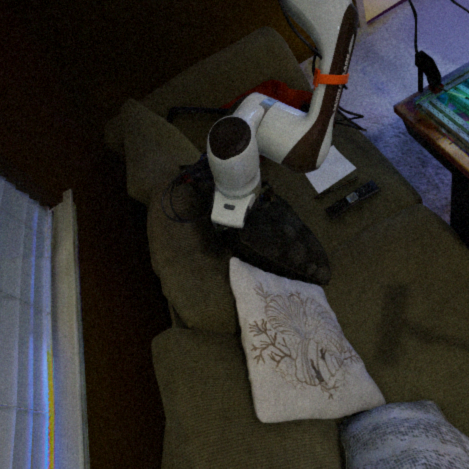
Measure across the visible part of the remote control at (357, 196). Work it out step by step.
True size: about 19.4 cm
Edges: (328, 214), (376, 185)
Size in the image = sqrt((376 - 328)^2 + (214 - 185)^2) = 56 px
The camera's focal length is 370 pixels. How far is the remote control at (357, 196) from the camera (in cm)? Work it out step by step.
Distance = focal length * true size / size in the image = 370 * 19.4 / 56 = 128.2 cm
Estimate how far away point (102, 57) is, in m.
2.156
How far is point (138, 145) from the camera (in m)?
1.382
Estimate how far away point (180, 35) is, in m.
2.180
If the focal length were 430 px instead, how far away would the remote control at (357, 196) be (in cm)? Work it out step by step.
Distance = focal length * true size / size in the image = 430 * 19.4 / 56 = 149.0 cm
